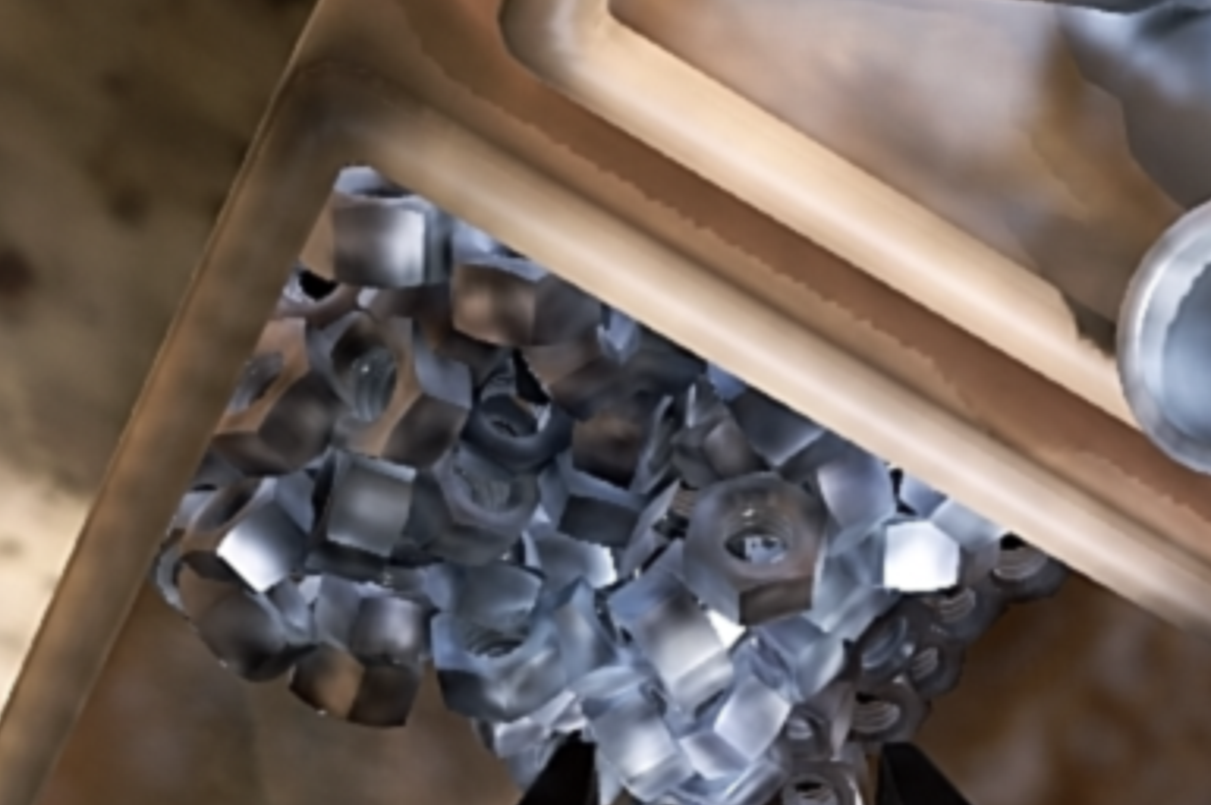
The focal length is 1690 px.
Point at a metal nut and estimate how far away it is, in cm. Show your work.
Location: (432, 394)
Edges: (380, 460), (415, 321)
Apparent size = sqrt((415 - 380)^2 + (460 - 321)^2) = 143 px
Physical size ≈ 1.4 cm
Distance from the camera = focal length * physical size / apparent size = 1690 * 1.4 / 143 = 16.5 cm
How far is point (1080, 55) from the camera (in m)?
0.126
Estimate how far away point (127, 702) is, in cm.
19.2
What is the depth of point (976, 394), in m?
0.090
